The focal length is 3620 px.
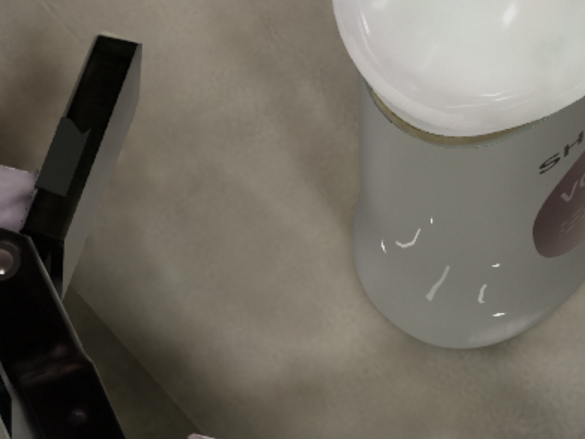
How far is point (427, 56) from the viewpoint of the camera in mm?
540

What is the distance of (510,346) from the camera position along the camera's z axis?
0.74 metres

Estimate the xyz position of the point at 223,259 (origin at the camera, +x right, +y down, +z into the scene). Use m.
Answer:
(-0.014, 0.008, 0.750)

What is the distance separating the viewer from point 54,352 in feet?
1.73

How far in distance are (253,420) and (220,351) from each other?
16 mm

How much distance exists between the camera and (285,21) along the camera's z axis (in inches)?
30.01

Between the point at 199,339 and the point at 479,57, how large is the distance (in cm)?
21.8

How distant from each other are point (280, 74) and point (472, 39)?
223 millimetres

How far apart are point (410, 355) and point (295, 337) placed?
0.02m

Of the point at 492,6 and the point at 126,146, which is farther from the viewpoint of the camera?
the point at 126,146

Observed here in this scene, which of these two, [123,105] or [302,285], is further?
[302,285]

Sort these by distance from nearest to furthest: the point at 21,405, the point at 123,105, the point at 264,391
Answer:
the point at 21,405 < the point at 123,105 < the point at 264,391

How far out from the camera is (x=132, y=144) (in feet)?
2.48

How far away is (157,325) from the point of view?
746 mm

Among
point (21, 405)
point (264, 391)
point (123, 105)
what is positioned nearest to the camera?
point (21, 405)

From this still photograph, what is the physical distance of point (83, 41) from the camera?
761 mm

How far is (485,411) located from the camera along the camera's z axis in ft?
2.43

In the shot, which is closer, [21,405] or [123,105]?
[21,405]

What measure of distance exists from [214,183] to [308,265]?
0.03m

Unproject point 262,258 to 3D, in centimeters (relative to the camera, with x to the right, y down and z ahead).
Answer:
(-0.6, 0.8, 75.0)

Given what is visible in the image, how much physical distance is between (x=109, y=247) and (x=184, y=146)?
0.088 feet

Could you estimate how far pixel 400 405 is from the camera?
0.74m

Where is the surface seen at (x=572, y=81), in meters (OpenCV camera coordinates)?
(0.042, -0.021, 0.541)
